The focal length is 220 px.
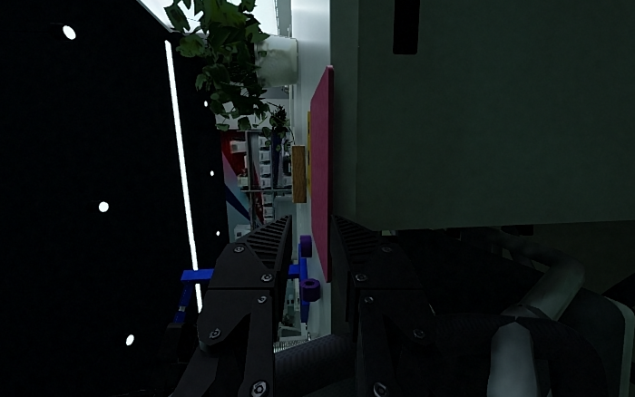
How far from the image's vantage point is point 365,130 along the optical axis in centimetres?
20.7

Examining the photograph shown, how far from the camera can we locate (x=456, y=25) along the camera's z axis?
20.1cm

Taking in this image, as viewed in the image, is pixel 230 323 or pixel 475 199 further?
pixel 475 199

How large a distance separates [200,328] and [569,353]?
356 mm

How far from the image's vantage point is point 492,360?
8.69 inches

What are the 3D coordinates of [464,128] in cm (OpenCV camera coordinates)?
(14.2, -6.9, 21.9)

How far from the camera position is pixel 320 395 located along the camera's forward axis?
0.738 feet

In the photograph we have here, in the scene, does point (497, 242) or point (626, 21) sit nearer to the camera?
point (626, 21)

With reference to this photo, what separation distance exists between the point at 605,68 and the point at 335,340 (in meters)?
0.38

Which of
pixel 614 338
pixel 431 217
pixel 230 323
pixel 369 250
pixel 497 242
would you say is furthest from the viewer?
pixel 497 242

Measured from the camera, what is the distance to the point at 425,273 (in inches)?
22.48

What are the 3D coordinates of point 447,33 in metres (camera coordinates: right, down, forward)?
(0.117, -0.151, 0.201)

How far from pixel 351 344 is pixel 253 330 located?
19.9cm

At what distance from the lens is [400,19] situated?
0.19 m

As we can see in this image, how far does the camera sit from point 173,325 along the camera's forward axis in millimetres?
309

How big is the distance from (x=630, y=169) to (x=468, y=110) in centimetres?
19.9

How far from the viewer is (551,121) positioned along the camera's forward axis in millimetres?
229
